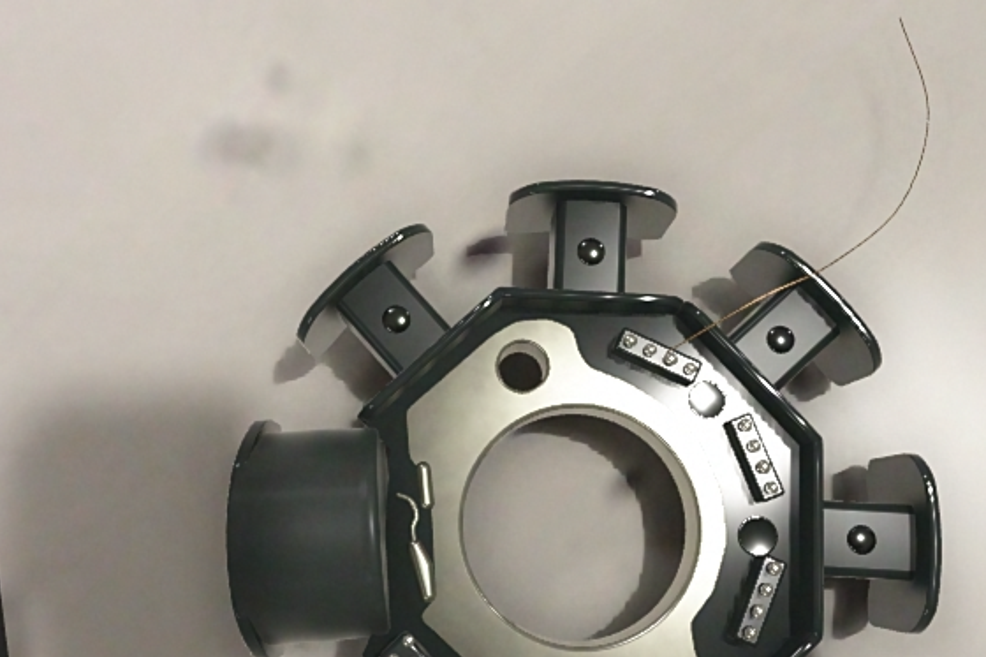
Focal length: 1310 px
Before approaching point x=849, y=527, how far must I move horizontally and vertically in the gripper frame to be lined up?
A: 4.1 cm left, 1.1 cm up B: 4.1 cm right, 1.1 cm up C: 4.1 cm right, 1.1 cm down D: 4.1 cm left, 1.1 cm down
C: 4.1 cm right, 1.1 cm down
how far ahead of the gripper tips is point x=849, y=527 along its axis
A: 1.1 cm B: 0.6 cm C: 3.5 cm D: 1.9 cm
C: 3.5 cm
